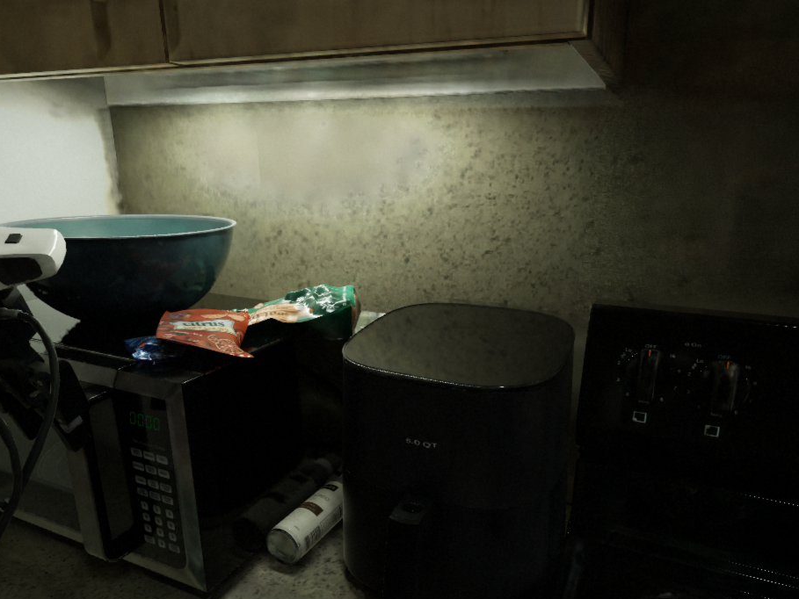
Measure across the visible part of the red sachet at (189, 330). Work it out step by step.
Actual size ≈ 10.1 cm
Opposite edges: (156, 329), (244, 333)
Apparent size = sqrt((244 - 156)^2 + (333 - 329)^2) = 88 px
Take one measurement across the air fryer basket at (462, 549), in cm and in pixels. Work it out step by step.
Actual size ≈ 23.8 cm
Opposite edges: (343, 539), (548, 549)
Apparent size = sqrt((548 - 343)^2 + (549 - 539)^2) = 205 px
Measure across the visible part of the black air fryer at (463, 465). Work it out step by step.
Actual size ≈ 25.7 cm
Opposite edges: (342, 459), (567, 471)
Apparent size = sqrt((567 - 342)^2 + (471 - 459)^2) = 225 px
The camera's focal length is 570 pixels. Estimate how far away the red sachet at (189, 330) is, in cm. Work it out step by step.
Depth = focal length * actual size / apparent size = 570 * 10.1 / 88 = 65.4 cm
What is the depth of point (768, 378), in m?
0.588
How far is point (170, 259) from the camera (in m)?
0.695
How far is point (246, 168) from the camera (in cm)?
91.6
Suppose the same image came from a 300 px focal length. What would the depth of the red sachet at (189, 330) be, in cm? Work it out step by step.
Depth = focal length * actual size / apparent size = 300 * 10.1 / 88 = 34.4 cm
